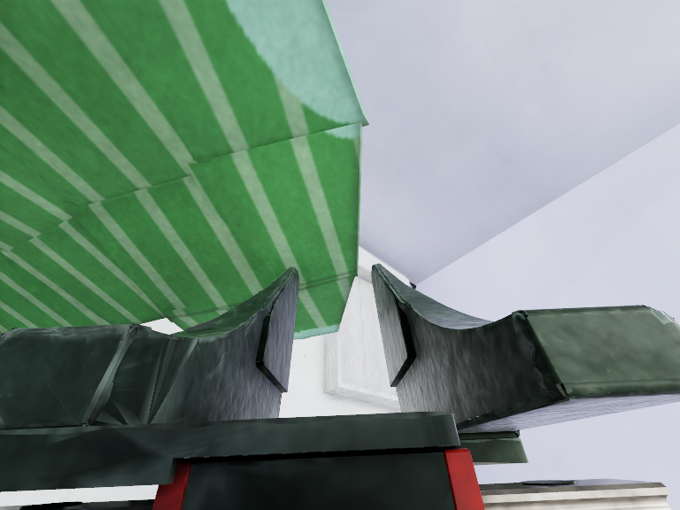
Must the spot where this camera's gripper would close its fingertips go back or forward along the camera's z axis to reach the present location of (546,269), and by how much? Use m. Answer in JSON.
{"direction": "forward", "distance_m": 0.469}

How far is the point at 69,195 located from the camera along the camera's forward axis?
5.12 inches

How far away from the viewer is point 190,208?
13.4 cm

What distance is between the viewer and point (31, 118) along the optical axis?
0.105 m

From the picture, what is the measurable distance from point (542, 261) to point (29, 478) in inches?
30.36

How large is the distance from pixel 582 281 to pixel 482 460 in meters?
0.648

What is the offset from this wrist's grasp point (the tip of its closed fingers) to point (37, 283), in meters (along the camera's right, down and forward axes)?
(-0.186, 0.015, 0.033)

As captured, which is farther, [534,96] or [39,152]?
[534,96]

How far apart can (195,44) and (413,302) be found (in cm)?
10.9

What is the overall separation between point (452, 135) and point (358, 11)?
0.286 meters

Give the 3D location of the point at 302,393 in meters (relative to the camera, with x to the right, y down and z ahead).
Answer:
(-0.059, 0.216, 0.442)

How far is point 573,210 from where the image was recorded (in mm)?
634

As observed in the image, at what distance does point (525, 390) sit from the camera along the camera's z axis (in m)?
0.037

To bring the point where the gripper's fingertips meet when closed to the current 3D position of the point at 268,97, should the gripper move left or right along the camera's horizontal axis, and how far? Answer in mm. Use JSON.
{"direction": "left", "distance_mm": 23}

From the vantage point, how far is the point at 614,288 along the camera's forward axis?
0.503 meters

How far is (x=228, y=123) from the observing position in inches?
4.32

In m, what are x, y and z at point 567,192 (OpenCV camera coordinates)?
(0.535, -0.147, 0.667)

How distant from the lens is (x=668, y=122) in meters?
0.553

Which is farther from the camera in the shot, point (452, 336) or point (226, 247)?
point (226, 247)

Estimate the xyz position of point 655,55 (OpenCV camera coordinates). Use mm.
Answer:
(540, -342, 485)

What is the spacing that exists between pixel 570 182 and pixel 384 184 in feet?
1.389

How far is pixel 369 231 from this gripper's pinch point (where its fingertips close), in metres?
0.656

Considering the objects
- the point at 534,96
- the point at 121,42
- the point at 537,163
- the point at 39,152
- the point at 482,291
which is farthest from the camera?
the point at 482,291

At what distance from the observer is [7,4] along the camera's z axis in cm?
8.2

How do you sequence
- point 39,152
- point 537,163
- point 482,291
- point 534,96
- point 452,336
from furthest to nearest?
point 482,291 → point 537,163 → point 534,96 → point 39,152 → point 452,336

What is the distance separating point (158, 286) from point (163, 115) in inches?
3.91
